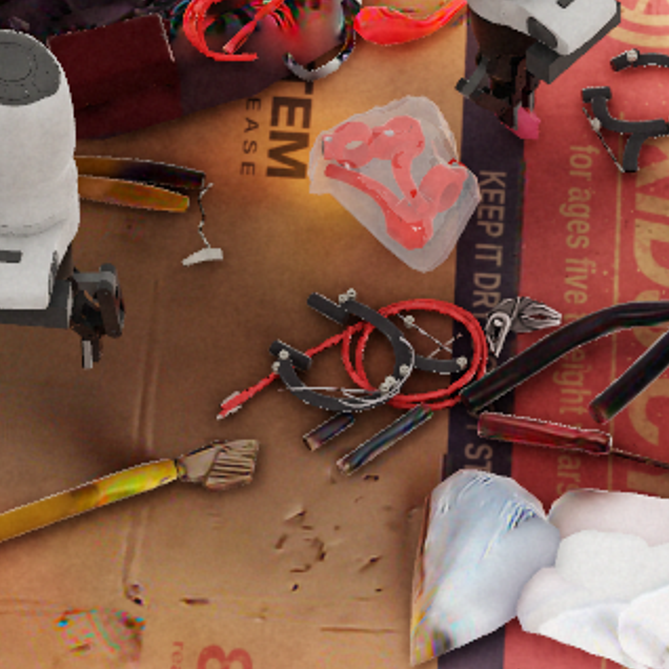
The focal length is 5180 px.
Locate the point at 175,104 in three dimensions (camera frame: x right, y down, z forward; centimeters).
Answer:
(-13.6, -19.7, 444.4)

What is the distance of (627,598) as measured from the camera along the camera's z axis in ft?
13.43

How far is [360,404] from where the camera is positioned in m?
4.25

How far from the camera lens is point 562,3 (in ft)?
13.90

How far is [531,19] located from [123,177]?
40.1cm

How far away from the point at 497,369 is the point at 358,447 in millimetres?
133

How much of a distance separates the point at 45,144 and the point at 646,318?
74.6 cm

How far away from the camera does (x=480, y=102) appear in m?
4.33

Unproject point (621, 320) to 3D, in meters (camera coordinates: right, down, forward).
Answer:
(0.237, -0.011, 4.272)

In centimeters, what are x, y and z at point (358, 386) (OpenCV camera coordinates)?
(2.0, 4.3, 427.3)

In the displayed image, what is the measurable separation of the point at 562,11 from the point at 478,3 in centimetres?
7.3

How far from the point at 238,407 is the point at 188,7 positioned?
1.262ft

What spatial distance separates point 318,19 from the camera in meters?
4.48

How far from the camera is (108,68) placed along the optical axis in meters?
4.40

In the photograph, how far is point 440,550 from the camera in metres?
4.12

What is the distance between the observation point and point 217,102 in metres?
4.45

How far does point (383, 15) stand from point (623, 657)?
695 mm

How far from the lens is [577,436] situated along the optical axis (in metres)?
4.22
